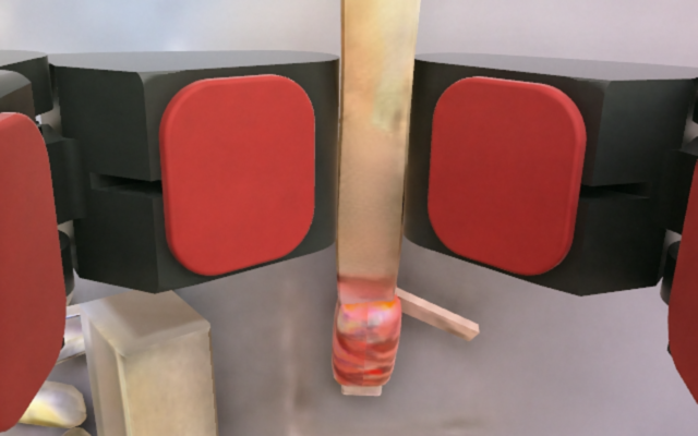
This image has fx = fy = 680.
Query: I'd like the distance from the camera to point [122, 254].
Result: Approximately 4.6 inches.
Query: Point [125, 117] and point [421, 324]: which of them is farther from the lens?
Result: It would be point [421, 324].
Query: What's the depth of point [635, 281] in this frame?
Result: Roughly 4.8 inches from the viewpoint.
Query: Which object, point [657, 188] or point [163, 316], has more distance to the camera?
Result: It would be point [163, 316].
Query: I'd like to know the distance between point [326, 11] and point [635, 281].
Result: Estimated: 4.1 inches.
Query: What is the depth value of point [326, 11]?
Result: Close to 7.0 inches.
